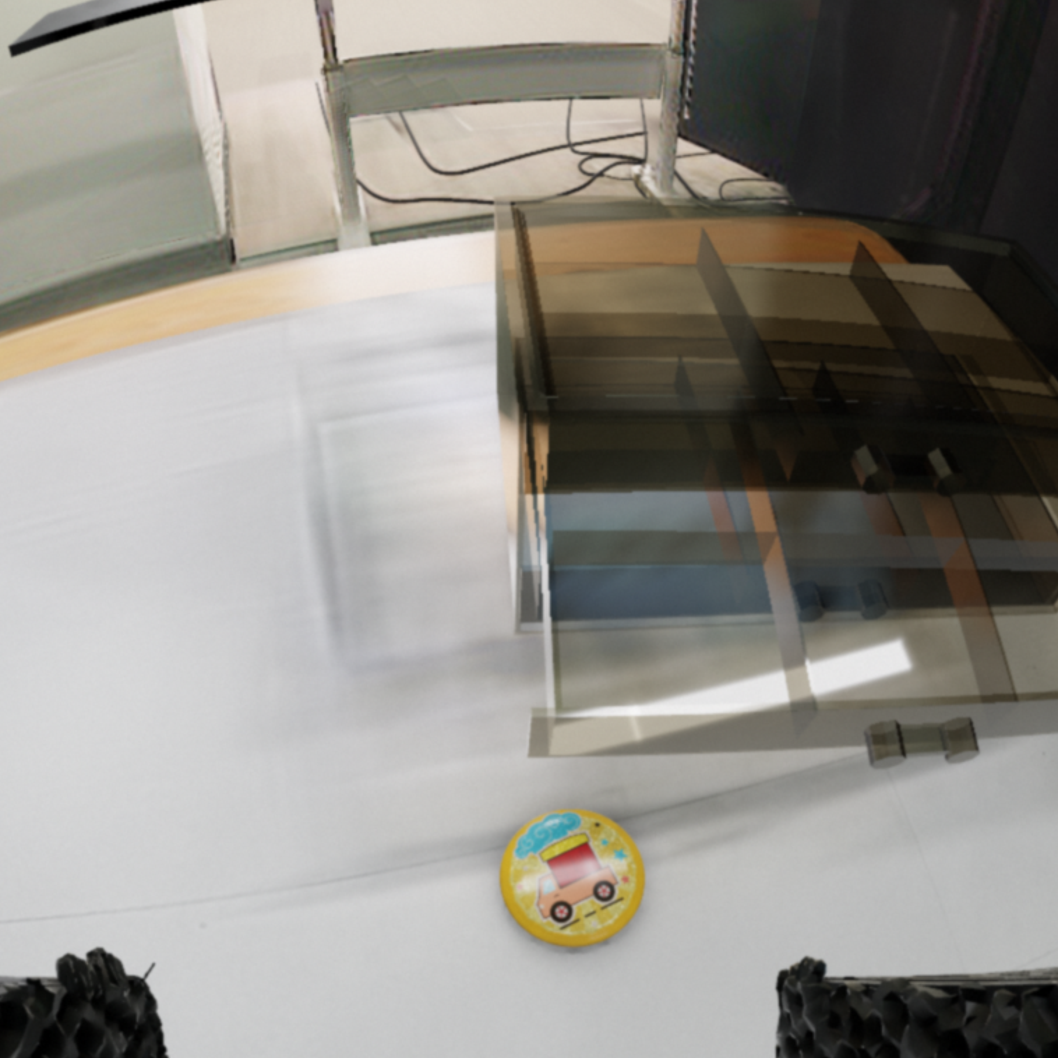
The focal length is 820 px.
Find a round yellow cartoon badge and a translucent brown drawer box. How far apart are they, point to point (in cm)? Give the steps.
Round yellow cartoon badge: pixel (565, 899), depth: about 22.3 cm
Translucent brown drawer box: pixel (743, 444), depth: about 21.1 cm
Gap across the image: about 13.6 cm
Depth gap = 22.3 - 21.1 = 1.2 cm
Distance = sqrt(gap across the image^2 + depth gap^2) = sqrt(13.6^2 + 1.2^2) = 13.7 cm
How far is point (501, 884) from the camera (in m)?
0.23
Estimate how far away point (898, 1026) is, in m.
0.06
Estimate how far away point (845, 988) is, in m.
0.07
